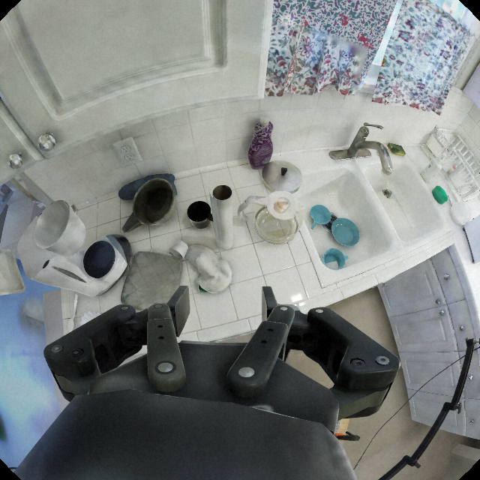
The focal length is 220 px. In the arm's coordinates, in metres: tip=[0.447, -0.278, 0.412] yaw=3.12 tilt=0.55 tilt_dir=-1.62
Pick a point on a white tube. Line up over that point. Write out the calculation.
White tube: pixel (220, 195)
Where the gripper would land: (233, 322)
Error right in the image ≈ -0.032 m
Error up in the image ≈ 0.271 m
Image right, in the arm's axes = (cos(yaw), sin(yaw)) = (cos(3.12), sin(3.12)) = (-1.000, 0.022)
Image up, in the arm's axes = (-sin(yaw), cos(yaw)) = (-0.022, -1.000)
Move = error right × image right + error up × image up = -0.032 × (-1.000, 0.022) + 0.271 × (-0.022, -1.000) = (0.026, -0.272) m
Target = tip + move = (0.447, -0.278) + (0.026, -0.272) = (0.473, -0.550) m
Length of the move = √(0.026² + (-0.272)²) = 0.273 m
Lined up to begin with (within 0.02 m)? 0.273 ≥ 0.02, so no
